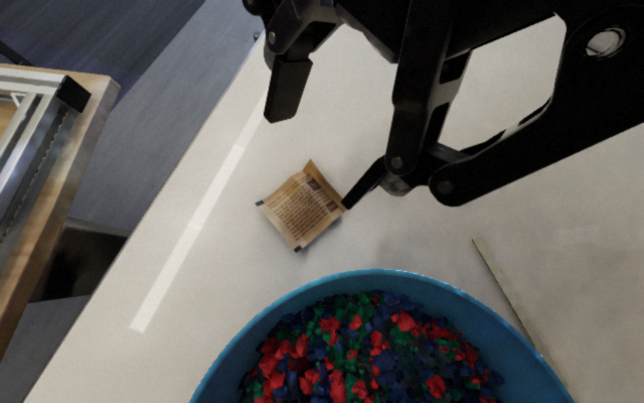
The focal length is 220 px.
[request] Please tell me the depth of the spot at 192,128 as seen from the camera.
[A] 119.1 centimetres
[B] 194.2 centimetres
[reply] A
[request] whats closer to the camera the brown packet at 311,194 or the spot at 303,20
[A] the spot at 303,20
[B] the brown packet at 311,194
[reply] A
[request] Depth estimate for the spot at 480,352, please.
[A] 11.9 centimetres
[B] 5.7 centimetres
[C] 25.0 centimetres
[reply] A
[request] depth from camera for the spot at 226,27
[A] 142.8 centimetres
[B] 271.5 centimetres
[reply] A
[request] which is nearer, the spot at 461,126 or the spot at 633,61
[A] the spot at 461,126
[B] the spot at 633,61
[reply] B
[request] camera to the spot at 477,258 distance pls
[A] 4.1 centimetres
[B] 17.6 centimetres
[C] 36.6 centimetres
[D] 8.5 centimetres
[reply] B
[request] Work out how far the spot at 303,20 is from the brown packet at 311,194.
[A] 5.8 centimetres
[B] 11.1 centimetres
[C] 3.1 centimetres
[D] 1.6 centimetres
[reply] B
